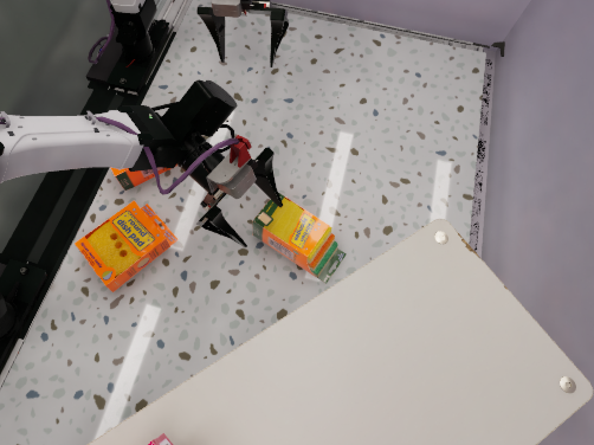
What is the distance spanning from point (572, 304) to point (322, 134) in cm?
51.9

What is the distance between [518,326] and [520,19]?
828 millimetres

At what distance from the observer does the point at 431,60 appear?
3.364 feet

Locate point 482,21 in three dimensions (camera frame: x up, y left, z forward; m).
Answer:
(0.461, -0.418, 1.044)

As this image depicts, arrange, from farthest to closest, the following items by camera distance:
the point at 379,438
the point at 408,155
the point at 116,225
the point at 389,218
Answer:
1. the point at 408,155
2. the point at 389,218
3. the point at 116,225
4. the point at 379,438

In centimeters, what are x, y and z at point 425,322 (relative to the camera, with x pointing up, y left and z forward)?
(-9.2, -11.8, 43.9)

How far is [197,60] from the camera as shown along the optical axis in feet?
3.192

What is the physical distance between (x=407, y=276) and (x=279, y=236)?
13.22 inches

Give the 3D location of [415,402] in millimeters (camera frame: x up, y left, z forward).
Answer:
(-156, -101, 412)

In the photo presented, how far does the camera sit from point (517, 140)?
34.27 inches

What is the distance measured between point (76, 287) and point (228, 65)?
0.567 metres

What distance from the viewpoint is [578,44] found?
0.737m

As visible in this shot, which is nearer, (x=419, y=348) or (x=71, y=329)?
(x=419, y=348)

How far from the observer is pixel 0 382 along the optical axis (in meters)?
0.690

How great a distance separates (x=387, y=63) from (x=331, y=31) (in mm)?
153

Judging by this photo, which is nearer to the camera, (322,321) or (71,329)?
(322,321)

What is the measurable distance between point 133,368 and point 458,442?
1.694 ft

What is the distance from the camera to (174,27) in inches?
39.48

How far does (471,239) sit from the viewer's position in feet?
2.999

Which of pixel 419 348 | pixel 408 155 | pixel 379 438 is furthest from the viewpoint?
pixel 408 155

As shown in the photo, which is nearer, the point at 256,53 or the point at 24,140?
the point at 24,140

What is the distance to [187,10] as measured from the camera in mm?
1030

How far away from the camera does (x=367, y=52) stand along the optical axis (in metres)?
1.020
